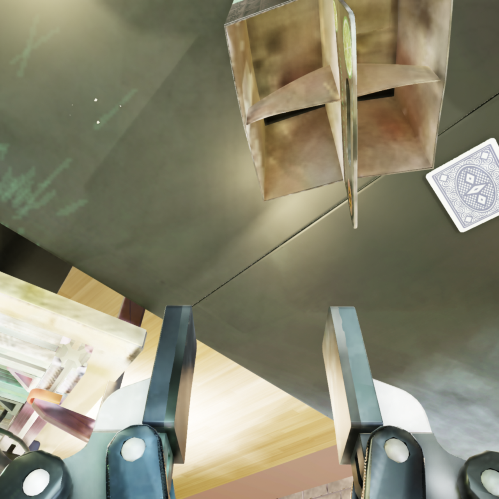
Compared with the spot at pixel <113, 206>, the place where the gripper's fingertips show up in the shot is lower.
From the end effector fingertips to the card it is 347 mm.
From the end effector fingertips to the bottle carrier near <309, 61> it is 265 mm.
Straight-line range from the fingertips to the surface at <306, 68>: 265 mm.
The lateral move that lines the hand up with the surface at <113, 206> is 141 mm to the left.
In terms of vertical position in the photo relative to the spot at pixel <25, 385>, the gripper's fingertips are further up.
